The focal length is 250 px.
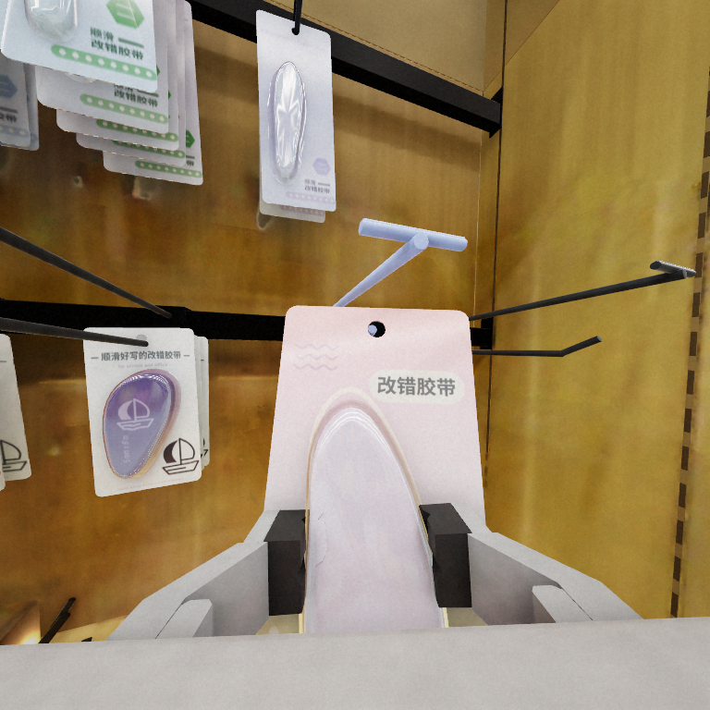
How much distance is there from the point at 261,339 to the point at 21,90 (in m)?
0.263

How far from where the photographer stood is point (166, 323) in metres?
0.254

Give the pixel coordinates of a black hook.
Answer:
(178,317)

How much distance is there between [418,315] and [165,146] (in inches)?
9.97

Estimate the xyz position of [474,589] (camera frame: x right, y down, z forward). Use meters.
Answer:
(0.029, 0.057, 0.061)

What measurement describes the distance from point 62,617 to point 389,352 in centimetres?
45.9

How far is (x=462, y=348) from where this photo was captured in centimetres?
9.6

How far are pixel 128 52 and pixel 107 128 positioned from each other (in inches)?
2.49

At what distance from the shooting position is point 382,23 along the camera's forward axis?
1.173 feet

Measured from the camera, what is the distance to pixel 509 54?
0.370 metres

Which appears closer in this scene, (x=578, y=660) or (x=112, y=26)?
(x=578, y=660)

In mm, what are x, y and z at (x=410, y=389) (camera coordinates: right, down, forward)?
(21, 13, 92)

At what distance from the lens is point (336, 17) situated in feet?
1.107

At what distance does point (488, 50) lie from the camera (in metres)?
0.407

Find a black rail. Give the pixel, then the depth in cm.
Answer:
(465, 103), 35.7 cm

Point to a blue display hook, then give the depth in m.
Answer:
[446,240], 0.084 m

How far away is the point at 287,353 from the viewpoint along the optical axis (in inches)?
3.77

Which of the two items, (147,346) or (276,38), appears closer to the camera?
(147,346)

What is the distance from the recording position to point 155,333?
0.207 m

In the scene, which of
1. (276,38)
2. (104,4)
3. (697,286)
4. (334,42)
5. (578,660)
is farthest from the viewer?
(334,42)
